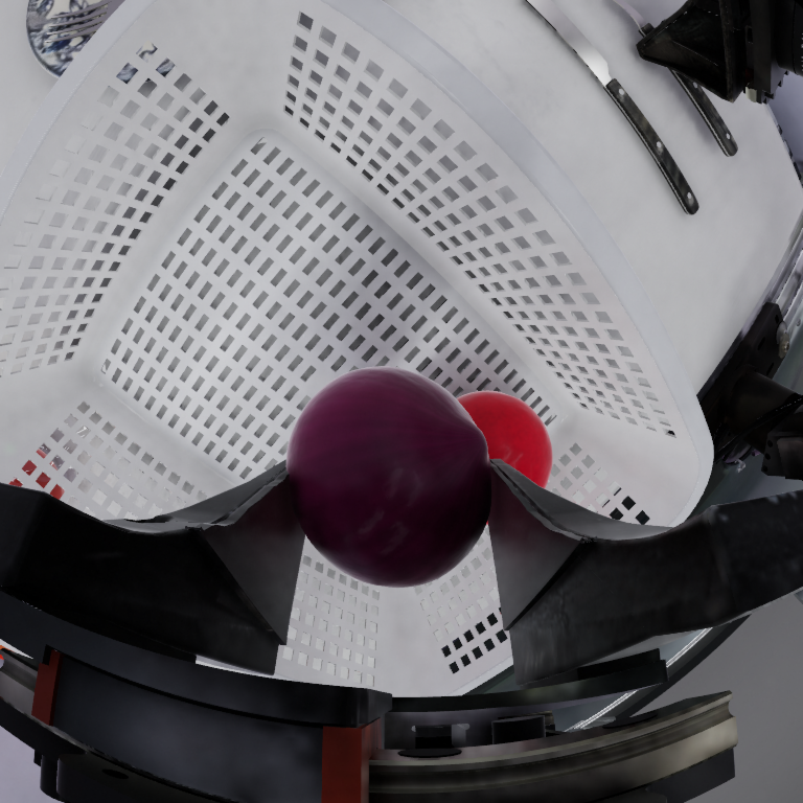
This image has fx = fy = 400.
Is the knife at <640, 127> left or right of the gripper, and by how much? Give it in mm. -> 159 mm right or so.
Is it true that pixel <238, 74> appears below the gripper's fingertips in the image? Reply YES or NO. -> NO.
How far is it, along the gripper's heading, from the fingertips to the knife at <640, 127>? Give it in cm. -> 18.2 cm in the pointing direction.
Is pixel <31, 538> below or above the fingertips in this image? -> Pixel <31, 538> appears below the fingertips in the image.
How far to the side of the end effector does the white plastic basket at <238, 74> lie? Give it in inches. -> Just about 2.7 in left.
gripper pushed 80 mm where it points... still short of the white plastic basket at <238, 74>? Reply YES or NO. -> YES
